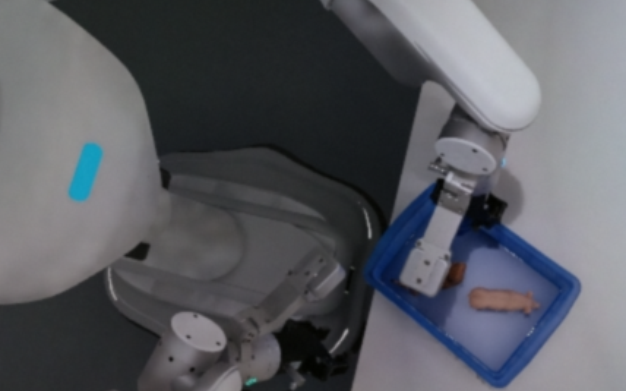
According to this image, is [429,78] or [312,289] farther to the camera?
[312,289]

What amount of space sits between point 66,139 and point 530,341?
2.008 ft

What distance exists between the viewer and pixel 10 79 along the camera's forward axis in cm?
61.9

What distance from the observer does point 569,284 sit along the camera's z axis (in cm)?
81.4

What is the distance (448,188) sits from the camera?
24.17 inches

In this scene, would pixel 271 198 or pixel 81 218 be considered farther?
pixel 271 198

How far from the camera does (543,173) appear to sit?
0.922 metres

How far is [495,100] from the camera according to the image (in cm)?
50.3

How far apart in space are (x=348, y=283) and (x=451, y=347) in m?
0.765

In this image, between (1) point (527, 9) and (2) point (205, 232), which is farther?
(2) point (205, 232)

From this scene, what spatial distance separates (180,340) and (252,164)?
3.888ft

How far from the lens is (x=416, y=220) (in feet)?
2.991

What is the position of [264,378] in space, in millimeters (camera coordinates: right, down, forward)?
(-53, 200, 681)

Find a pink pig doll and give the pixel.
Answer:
[477, 293]

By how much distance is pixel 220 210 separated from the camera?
1.510 meters

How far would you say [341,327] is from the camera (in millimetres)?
1586

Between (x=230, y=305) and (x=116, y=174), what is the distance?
933mm

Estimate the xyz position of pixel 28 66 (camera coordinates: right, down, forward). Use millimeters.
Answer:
(-283, -128, 625)
